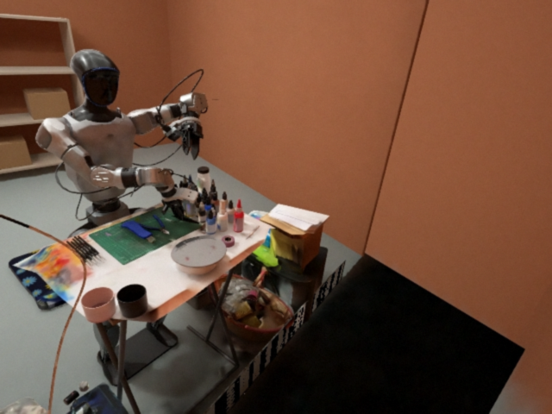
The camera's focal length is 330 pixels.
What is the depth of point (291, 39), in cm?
231.6
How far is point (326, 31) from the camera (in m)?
2.09
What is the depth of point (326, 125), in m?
2.29
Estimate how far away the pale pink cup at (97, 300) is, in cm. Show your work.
Actual size ~ 8.6 cm
Opposite edges: (94, 288), (103, 321)
Size in the image = sqrt((103 - 94)**2 + (321 - 288)**2) = 34 px
Distance = focal length * actual size / size in the image = 330 * 8.6 / 34 = 83.5 cm
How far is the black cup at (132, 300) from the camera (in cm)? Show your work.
Actual size ~ 8.4 cm
Opposite edges: (129, 284), (137, 317)
Size in the image = sqrt((137 - 129)**2 + (317 - 284)**2) = 34 px
Distance = focal length * actual size / size in the image = 330 * 8.4 / 34 = 81.5 cm
